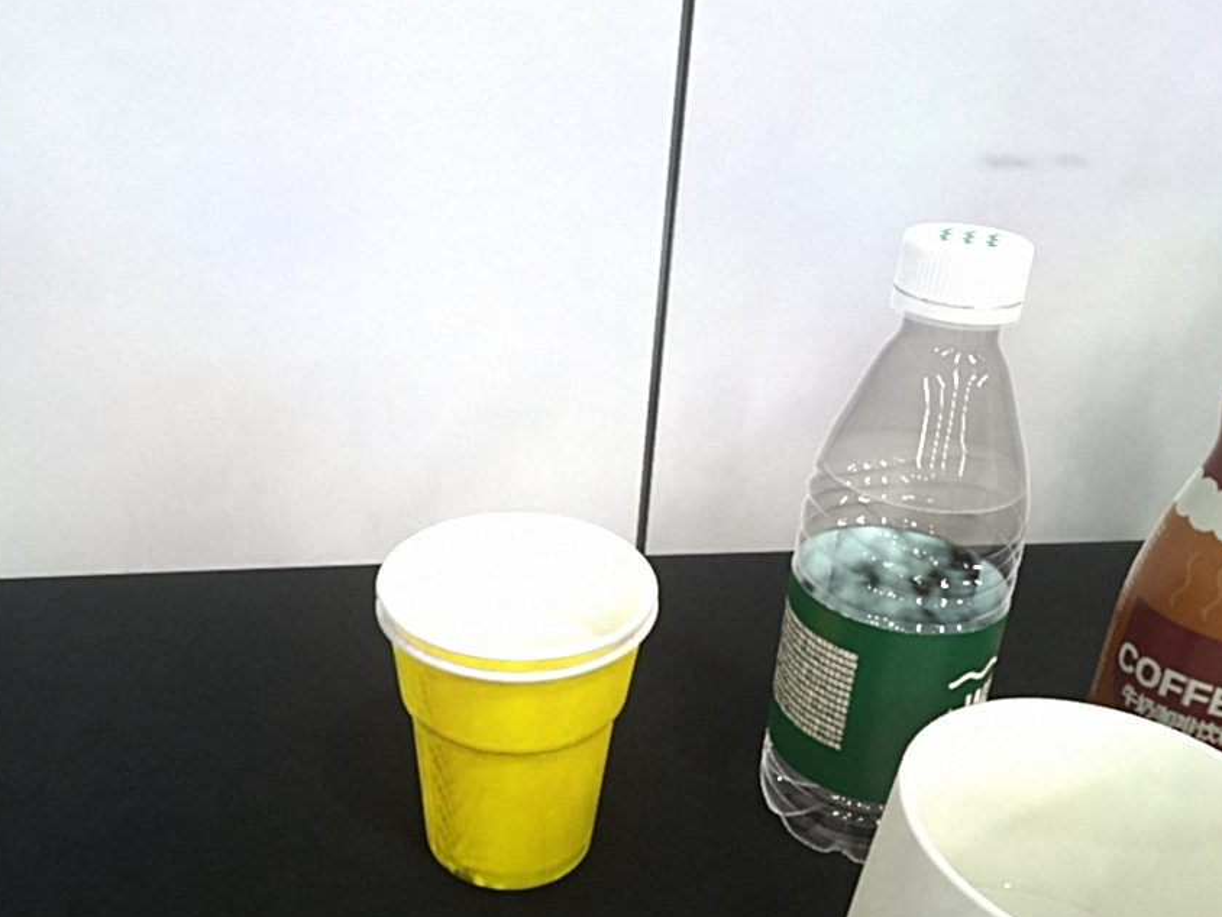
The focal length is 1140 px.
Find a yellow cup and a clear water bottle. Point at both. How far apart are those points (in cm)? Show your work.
Yellow cup: at (552, 729), depth ≈ 29.1 cm
Clear water bottle: at (904, 610), depth ≈ 29.5 cm
Offset in the image plane ≈ 9.5 cm
Depth offset = 29.5 - 29.1 = 0.4 cm
Distance = √(offset in the image plane² + depth offset²) = √(9.5² + 0.4²) = 9.5 cm
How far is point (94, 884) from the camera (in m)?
0.319
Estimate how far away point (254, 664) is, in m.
0.417
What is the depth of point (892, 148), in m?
0.440
